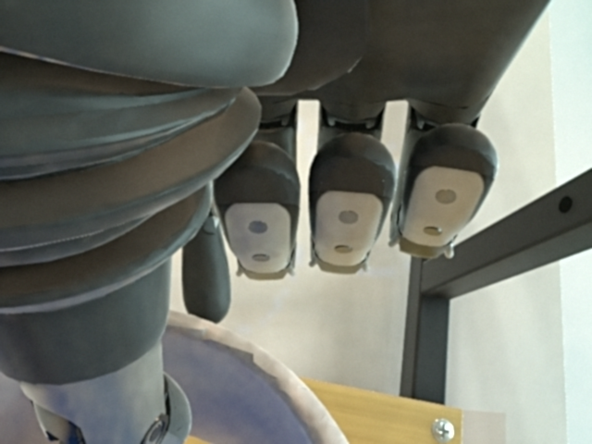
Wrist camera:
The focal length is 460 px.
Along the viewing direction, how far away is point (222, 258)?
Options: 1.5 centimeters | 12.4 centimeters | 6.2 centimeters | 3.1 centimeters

12.4 centimeters

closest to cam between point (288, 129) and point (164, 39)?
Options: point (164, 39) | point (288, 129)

point (164, 39)

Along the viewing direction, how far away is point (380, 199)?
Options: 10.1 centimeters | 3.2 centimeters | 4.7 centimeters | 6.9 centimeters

6.9 centimeters

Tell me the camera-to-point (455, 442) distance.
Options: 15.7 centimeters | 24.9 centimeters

24.9 centimeters

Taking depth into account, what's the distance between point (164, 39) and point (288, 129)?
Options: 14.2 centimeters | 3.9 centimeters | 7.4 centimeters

7.4 centimeters

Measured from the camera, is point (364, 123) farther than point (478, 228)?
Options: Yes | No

No

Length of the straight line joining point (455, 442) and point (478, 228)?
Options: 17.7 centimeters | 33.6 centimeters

17.7 centimeters

